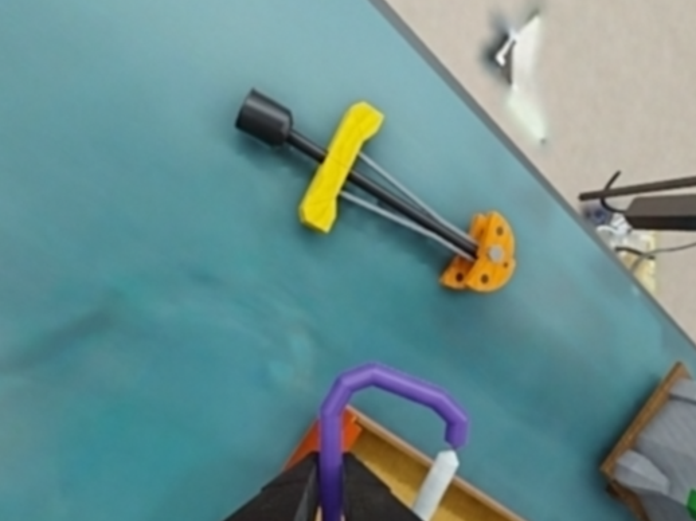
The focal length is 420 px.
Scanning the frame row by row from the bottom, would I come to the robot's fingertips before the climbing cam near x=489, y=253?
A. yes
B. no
A
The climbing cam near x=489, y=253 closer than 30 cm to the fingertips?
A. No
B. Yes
B
